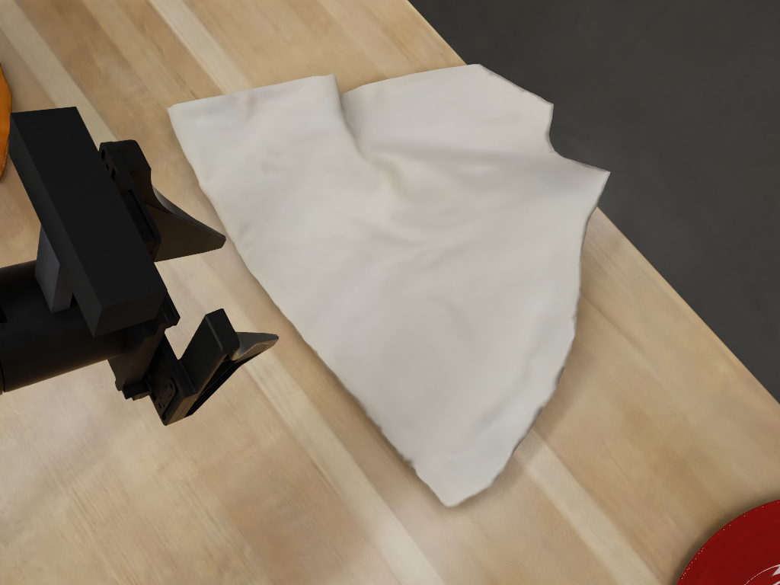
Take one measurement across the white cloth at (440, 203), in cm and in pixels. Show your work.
Real size ≈ 30.1 cm
Opposite edges: (293, 326), (552, 112)
Size in pixels = √((552 - 293)² + (326 - 112)²) = 336 px
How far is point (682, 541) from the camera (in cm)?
53.1
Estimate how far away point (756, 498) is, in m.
0.538
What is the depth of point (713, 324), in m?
1.607
